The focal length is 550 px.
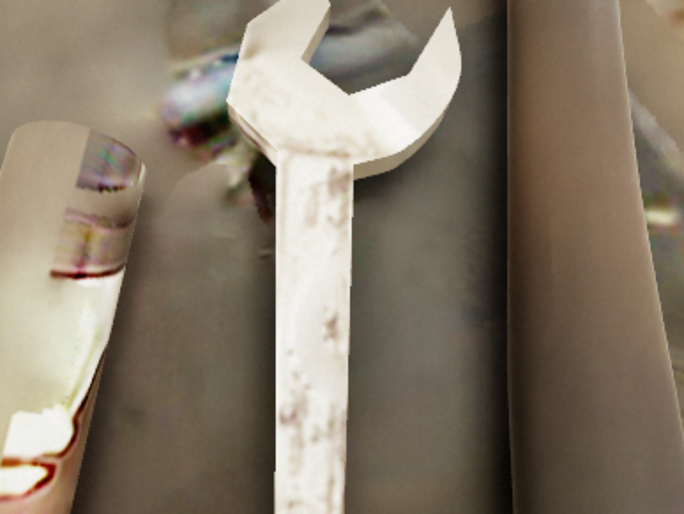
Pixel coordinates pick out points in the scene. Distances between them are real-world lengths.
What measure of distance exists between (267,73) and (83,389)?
0.09 metres

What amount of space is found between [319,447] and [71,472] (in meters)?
0.05

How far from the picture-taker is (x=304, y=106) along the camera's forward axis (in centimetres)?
13.8

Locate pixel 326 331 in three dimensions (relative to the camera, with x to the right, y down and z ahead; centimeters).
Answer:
(-0.4, 1.6, 11.8)

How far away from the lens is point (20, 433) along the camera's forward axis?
0.322 ft

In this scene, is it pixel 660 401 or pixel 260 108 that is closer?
pixel 660 401

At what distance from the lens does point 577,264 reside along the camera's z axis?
0.12 metres

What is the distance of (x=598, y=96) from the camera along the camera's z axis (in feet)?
0.45

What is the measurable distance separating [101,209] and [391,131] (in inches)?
2.76

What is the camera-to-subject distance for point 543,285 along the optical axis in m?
0.12

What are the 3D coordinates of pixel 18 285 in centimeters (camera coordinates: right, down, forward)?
(-6.6, 0.6, 10.6)

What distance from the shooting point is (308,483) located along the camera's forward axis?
0.11 metres

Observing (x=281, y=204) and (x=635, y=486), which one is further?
(x=281, y=204)

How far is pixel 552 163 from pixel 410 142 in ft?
0.10

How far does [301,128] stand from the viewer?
0.14 meters

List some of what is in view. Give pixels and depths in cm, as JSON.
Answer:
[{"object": "brown pipe", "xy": [25, 389], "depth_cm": 10.1}, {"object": "spanner", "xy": [317, 242], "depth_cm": 12.5}]

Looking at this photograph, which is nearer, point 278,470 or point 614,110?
point 278,470

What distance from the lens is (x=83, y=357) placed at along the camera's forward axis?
0.366 ft
